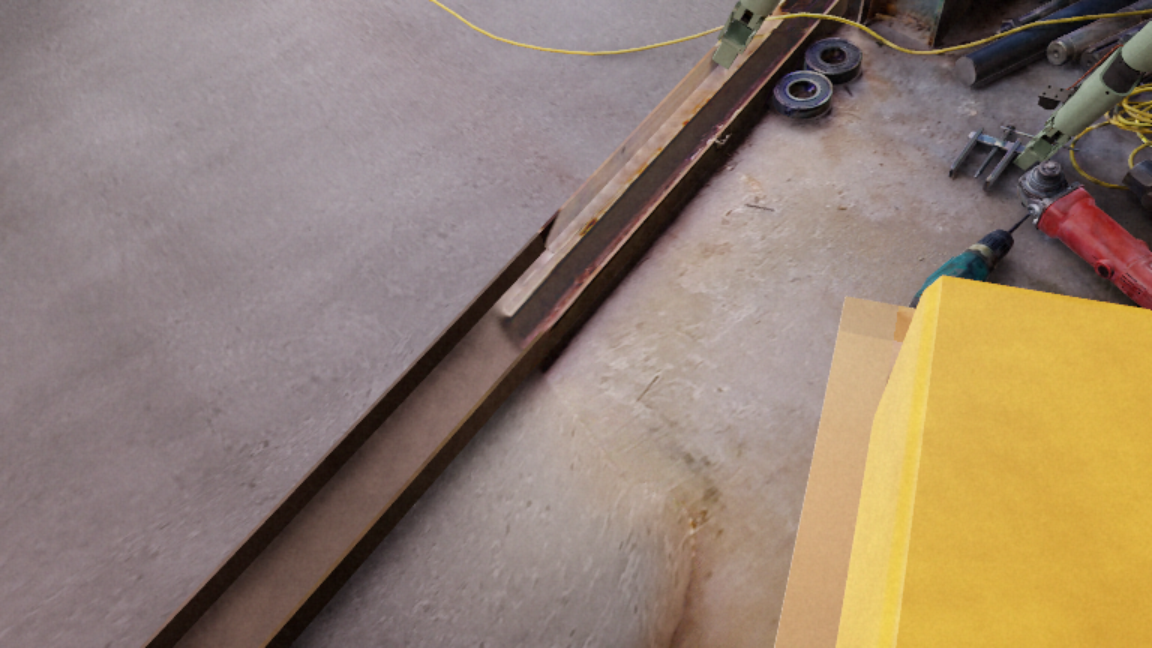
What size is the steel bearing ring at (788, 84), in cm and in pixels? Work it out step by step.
True span: about 9.7 cm
Edges: (774, 94), (832, 94)
Span in pixels = 832 - 774 = 58 px
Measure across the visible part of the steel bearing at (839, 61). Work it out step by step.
True span: about 10.2 cm
Edges: (810, 46), (859, 72)
Span in pixels = sqrt((859 - 810)^2 + (72 - 46)^2) = 55 px
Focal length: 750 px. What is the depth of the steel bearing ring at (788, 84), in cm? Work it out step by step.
Distance = focal length * true span / span in pixels = 750 * 9.7 / 58 = 125.4 cm
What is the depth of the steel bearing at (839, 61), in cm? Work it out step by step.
Distance = focal length * true span / span in pixels = 750 * 10.2 / 55 = 139.1 cm
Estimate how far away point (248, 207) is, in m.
1.403
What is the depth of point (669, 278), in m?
1.154
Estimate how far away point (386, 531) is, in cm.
99.5
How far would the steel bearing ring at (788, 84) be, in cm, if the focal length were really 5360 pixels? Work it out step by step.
Distance = focal length * true span / span in pixels = 5360 * 9.7 / 58 = 896.4 cm
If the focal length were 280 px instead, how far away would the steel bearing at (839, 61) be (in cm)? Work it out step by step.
Distance = focal length * true span / span in pixels = 280 * 10.2 / 55 = 51.9 cm
